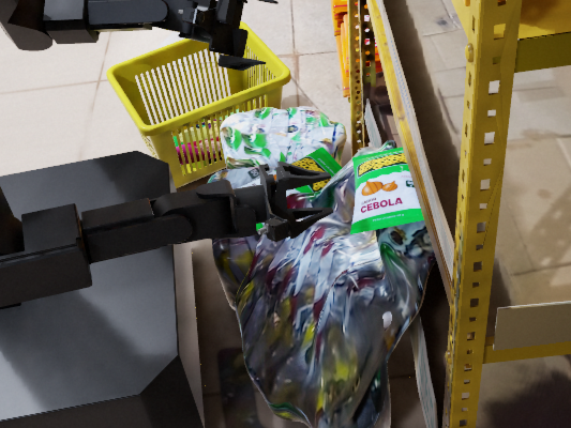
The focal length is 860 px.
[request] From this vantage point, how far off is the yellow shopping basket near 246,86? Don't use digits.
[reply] Seven feet
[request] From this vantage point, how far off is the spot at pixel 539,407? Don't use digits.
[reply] Four feet
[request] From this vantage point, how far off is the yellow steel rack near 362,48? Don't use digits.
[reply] Six feet
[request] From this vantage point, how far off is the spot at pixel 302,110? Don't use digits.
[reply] Six feet
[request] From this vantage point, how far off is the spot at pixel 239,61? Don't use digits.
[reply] Five feet
